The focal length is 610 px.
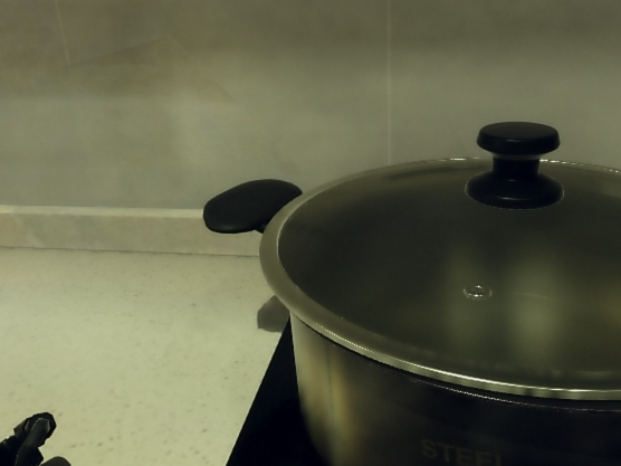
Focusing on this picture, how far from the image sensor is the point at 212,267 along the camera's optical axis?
1.914ft

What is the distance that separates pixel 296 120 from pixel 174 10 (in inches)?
5.60

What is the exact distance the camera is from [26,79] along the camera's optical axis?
23.15 inches

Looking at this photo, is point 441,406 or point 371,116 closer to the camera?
point 441,406

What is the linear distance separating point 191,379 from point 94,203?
282 mm

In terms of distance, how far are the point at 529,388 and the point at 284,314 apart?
0.303 metres

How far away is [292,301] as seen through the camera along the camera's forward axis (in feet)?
0.895

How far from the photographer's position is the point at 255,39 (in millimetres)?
529

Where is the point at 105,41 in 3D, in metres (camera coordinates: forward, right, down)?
(0.556, -0.188, -0.175)

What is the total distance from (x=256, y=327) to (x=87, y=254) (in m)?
0.243

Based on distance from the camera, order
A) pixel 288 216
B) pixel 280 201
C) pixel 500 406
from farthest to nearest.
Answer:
pixel 280 201 → pixel 288 216 → pixel 500 406

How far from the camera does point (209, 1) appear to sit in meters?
0.523

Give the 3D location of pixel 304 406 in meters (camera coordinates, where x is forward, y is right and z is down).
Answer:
(0.334, -0.003, 0.095)

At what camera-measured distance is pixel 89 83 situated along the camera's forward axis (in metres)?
0.576

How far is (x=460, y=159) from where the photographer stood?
0.449m

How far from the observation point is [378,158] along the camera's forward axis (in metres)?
0.551

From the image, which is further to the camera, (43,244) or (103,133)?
(43,244)
